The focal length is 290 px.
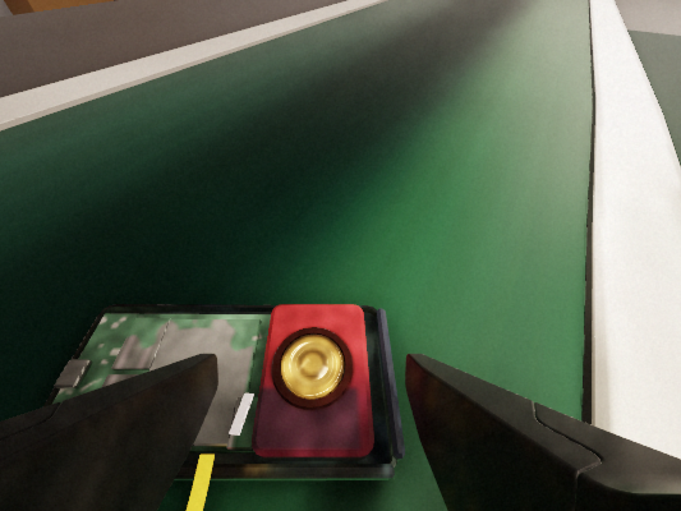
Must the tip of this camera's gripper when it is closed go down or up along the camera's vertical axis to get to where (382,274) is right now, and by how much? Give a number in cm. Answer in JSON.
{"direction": "up", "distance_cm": 2.5}

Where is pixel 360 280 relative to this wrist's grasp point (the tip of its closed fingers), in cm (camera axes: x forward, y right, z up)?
(5.5, 1.8, 2.2)

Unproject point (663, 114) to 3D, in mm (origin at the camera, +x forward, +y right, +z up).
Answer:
(268, 290, 127)

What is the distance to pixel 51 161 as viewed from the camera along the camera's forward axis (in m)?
0.194

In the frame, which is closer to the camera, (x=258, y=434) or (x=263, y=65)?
(x=258, y=434)

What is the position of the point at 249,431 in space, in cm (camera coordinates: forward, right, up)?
(8.2, -2.7, -5.1)

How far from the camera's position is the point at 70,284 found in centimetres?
12.8

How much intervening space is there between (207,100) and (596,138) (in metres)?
0.335

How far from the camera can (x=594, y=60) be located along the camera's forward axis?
14.70 inches

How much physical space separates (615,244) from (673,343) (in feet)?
0.179

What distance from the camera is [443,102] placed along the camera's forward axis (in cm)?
28.2

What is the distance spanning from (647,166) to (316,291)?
9.76 inches

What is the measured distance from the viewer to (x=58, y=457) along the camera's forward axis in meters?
0.037

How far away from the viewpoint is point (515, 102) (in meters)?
0.287

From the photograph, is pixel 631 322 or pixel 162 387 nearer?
pixel 162 387

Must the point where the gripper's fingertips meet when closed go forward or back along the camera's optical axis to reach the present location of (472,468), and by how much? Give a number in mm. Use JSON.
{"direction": "back", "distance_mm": 33}

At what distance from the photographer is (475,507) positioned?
0.156 feet

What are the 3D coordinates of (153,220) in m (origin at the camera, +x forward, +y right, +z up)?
(0.158, -0.106, 0.020)

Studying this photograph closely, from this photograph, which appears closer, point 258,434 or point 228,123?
point 258,434

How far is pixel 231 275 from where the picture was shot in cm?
13.6

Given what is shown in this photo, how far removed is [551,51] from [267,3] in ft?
1.793

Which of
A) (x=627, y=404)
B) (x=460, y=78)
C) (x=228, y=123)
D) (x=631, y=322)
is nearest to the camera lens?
(x=627, y=404)

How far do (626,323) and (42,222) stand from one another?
0.948ft

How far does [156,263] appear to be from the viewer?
0.138 metres

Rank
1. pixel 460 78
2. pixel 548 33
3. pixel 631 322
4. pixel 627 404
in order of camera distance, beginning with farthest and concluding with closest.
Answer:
pixel 548 33 > pixel 460 78 > pixel 631 322 > pixel 627 404

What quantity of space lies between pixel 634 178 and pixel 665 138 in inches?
3.34

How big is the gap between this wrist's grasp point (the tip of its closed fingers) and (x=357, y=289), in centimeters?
5.7
